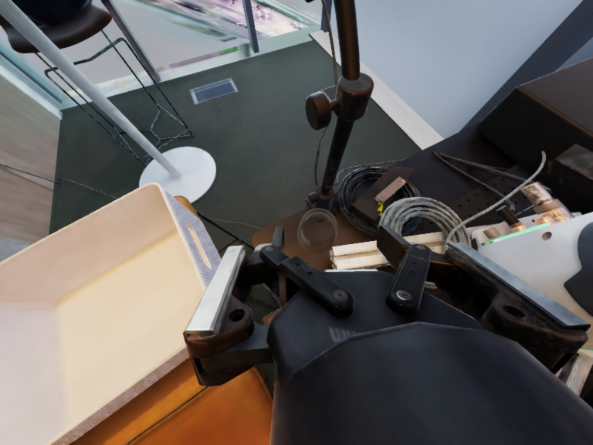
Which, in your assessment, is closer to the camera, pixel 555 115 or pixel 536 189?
pixel 536 189

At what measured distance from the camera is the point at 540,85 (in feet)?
1.17

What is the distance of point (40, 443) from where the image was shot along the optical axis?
0.952 feet

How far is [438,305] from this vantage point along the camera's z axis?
0.08 metres

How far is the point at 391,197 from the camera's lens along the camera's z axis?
34.3 cm

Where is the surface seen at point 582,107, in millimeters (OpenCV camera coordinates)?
(523, -211, 331)

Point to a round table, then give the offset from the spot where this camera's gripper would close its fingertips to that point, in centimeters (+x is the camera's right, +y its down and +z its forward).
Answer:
[187, 181], offset (-87.3, -32.5, 122.4)

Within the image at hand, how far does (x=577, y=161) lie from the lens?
0.33 m

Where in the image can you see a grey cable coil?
(394, 211)

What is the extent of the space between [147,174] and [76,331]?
4.580 feet

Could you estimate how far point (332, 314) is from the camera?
7.0cm

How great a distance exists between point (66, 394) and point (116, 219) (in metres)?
0.34

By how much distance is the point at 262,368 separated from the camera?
41.2 cm

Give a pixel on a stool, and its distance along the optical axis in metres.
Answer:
(58, 34), 0.930 metres

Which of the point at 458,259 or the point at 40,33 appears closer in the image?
the point at 458,259

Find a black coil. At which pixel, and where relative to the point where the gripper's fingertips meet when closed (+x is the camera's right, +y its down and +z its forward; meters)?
[374,173], offset (0.140, -0.113, 0.223)

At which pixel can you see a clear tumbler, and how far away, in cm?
(313, 232), 28.6 cm

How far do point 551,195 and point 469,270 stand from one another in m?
0.52

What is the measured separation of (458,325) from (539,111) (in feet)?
1.80

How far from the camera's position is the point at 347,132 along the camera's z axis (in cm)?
19.7

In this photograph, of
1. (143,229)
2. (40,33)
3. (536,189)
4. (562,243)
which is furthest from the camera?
(40,33)

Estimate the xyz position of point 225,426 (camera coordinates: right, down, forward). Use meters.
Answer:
(-0.125, 0.361, 0.320)
